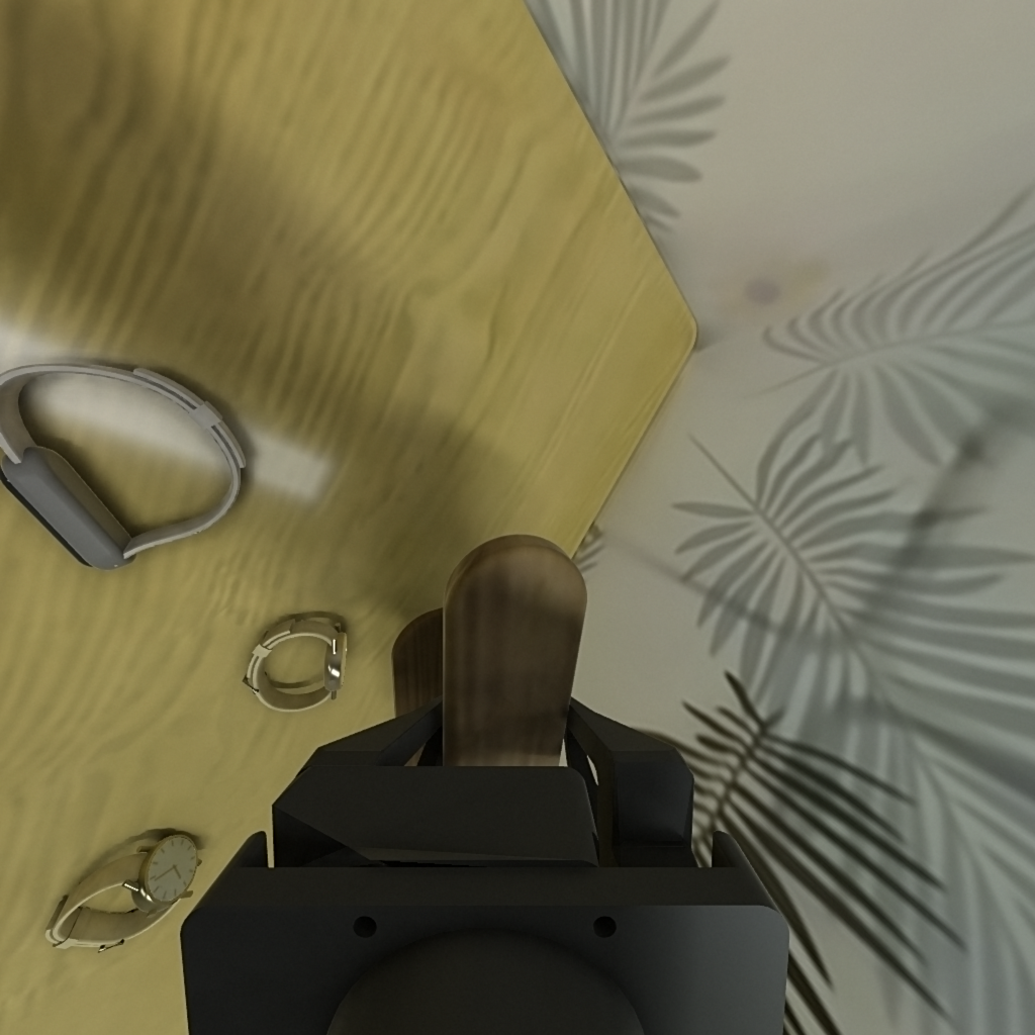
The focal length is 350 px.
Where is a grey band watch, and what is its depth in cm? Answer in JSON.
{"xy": [29, 464], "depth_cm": 11.5}
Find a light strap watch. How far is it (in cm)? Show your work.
Position in the image: (331, 676)
Opposite edges: (290, 711), (298, 621)
Apparent span = sqrt((298 - 290)^2 + (711 - 621)^2) = 90 px
Physical span ≈ 5.3 cm
Depth = focal length * physical span / apparent span = 350 * 5.3 / 90 = 20.6 cm
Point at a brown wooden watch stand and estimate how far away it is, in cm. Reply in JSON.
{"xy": [522, 687], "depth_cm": 12.9}
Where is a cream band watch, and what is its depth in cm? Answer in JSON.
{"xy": [175, 861], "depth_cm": 19.7}
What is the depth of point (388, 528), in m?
0.21
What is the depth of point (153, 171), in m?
0.12
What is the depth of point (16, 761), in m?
0.15
